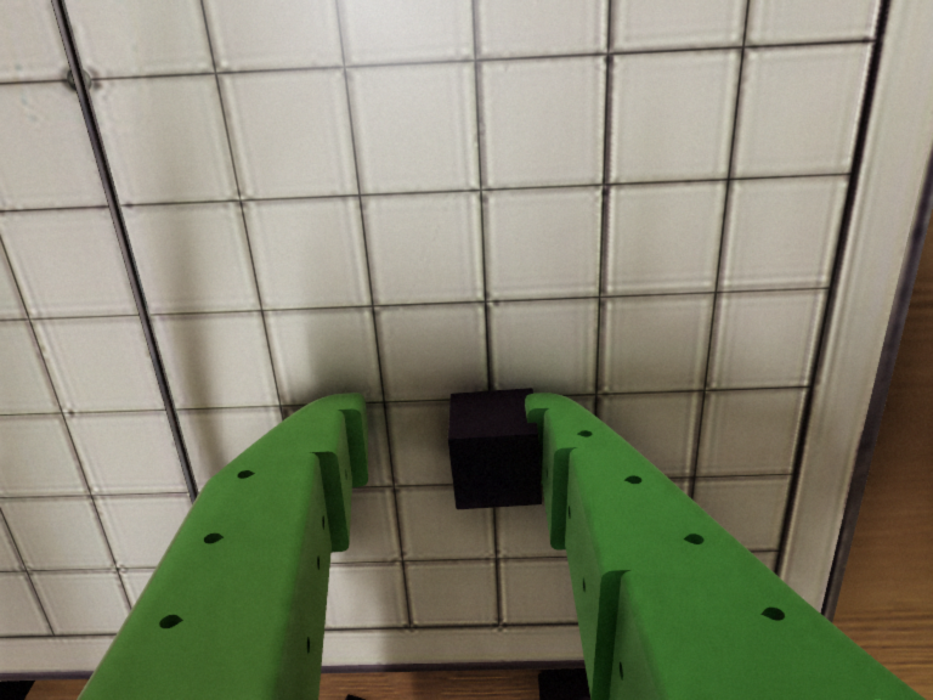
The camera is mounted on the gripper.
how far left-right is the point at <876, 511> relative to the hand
Right 75 millimeters.
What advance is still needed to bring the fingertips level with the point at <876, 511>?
17 millimeters.
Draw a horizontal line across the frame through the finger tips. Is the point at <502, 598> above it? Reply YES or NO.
NO.
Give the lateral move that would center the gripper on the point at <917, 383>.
Right 75 millimeters.
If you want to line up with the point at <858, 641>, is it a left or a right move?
Right.
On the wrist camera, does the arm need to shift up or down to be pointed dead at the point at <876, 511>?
Down.
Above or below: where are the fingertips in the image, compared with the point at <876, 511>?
Above.
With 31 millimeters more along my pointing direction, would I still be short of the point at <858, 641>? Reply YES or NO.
NO.
